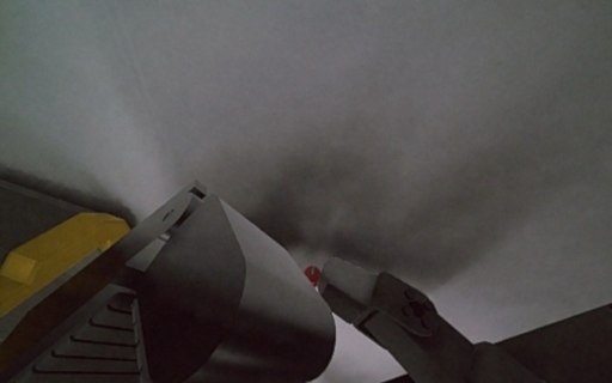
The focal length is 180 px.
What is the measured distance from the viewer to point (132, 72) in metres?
0.07

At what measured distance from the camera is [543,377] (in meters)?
0.22

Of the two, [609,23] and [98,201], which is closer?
[609,23]

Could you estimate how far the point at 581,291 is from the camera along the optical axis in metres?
0.08

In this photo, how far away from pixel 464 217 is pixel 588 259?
5.0 cm

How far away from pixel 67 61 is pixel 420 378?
199mm

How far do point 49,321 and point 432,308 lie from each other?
0.11 m

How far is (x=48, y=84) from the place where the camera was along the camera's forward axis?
88 mm

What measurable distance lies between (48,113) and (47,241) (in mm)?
72

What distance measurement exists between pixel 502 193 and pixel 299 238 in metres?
0.09

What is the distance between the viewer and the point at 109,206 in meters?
0.14

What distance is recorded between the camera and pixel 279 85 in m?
0.06

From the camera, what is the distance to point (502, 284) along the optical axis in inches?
3.61

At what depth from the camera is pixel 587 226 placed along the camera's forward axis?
0.07 meters

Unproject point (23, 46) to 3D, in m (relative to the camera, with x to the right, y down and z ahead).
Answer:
(-0.124, -0.063, 0.079)

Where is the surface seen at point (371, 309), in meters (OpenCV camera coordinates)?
(0.027, 0.049, 0.075)

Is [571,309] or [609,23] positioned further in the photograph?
[571,309]

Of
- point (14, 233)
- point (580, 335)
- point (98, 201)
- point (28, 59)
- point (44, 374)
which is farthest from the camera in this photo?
point (580, 335)

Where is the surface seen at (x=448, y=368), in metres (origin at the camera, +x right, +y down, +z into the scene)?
(0.050, 0.061, 0.063)

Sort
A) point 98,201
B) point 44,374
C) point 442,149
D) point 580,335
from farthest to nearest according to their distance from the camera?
point 580,335, point 98,201, point 442,149, point 44,374

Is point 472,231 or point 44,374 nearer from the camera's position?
point 44,374

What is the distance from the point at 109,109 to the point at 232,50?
0.08m

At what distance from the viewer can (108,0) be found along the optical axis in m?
0.06
